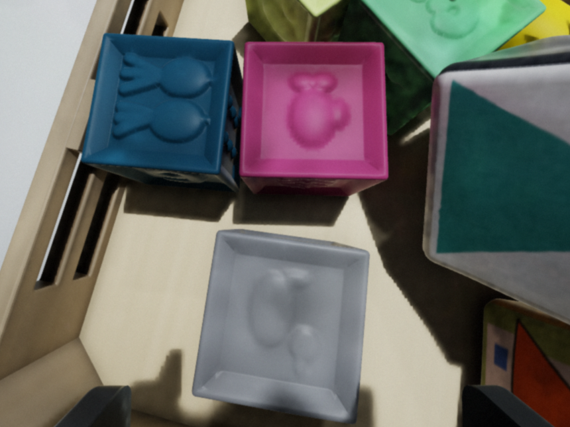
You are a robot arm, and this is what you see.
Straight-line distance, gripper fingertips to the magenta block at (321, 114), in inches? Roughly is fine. 3 in
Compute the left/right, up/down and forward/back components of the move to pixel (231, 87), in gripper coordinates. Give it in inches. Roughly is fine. left: 1 in / up: 4 in / forward: 2 in
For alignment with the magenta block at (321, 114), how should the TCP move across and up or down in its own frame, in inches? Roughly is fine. right: 1 in / up: 3 in
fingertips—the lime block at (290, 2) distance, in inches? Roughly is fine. 6 in
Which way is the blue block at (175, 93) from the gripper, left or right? left
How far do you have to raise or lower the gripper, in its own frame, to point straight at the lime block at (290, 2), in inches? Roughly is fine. up: 5 in
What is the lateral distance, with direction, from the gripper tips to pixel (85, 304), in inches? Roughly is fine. left: 4 in
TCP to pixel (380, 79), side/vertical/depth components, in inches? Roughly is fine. right: 1 in / up: 4 in / forward: 1 in
